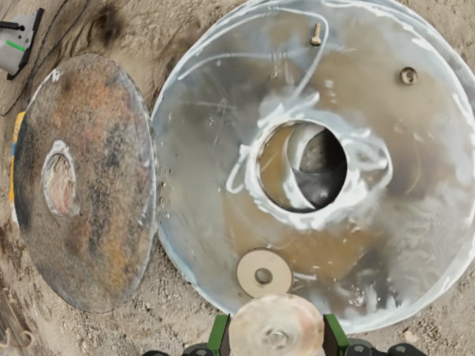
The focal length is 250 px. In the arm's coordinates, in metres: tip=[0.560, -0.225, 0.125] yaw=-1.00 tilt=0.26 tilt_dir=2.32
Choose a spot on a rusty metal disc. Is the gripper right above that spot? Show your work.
Rusty metal disc: at (116, 220)
Spot straight below the gripper: (299, 269)
Gap right in the image ≈ -0.194 m
Gap up in the image ≈ 0.046 m
Image right, in the arm's axes = (cos(yaw), sin(yaw)) = (cos(-1.00), sin(-1.00)) = (0.540, -0.841)
Image up, in the arm's axes = (-sin(yaw), cos(yaw)) = (0.841, 0.540)
Move = gap right × image right + gap up × image up = -0.194 × (0.540, -0.841) + 0.046 × (0.841, 0.540) = (-0.066, 0.188) m
Goal = tip + move = (0.560, -0.225) + (-0.066, 0.188) = (0.494, -0.037) m
Length of the move = √((-0.066)² + 0.188²) = 0.199 m
Lined up (within 0.02 m)? 0.199 ≥ 0.02, so no
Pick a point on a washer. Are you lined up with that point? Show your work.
Washer: at (256, 257)
Spot straight below the gripper: (299, 269)
Gap right in the image ≈ -0.044 m
Gap up in the image ≈ 0.011 m
Image right, in the arm's axes = (cos(yaw), sin(yaw)) = (cos(-1.00), sin(-1.00)) = (0.540, -0.841)
Image up, in the arm's axes = (-sin(yaw), cos(yaw)) = (0.841, 0.540)
Move = gap right × image right + gap up × image up = -0.044 × (0.540, -0.841) + 0.011 × (0.841, 0.540) = (-0.015, 0.043) m
Goal = tip + move = (0.560, -0.225) + (-0.015, 0.043) = (0.545, -0.182) m
Length of the move = √((-0.015)² + 0.043²) = 0.046 m
Lined up (within 0.02 m)? 0.046 ≥ 0.02, so no
